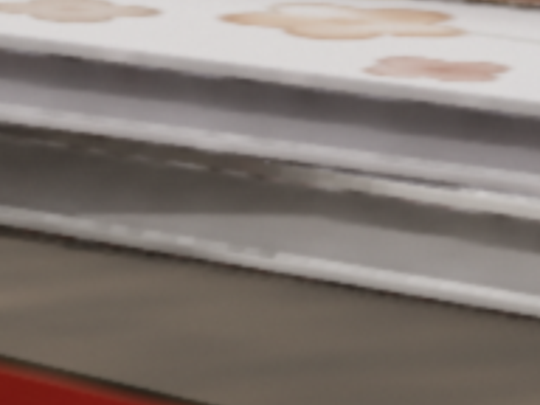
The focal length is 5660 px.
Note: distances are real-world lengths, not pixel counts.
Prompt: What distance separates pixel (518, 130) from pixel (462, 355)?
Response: Somewhere around 2.3 cm.

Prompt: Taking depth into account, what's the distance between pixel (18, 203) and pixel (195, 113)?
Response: They're about 2.2 cm apart.

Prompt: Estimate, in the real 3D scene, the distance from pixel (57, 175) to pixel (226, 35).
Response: Around 1.8 cm, point to point.

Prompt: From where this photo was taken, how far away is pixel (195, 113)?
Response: Estimated at 44.4 cm.

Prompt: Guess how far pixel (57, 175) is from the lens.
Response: Maybe 45.5 cm.

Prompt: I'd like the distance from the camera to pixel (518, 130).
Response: I'd estimate 43.0 cm.

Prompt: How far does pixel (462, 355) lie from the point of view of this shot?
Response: Maybe 41.5 cm.

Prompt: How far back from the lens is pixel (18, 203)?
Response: Somewhere near 45.8 cm.

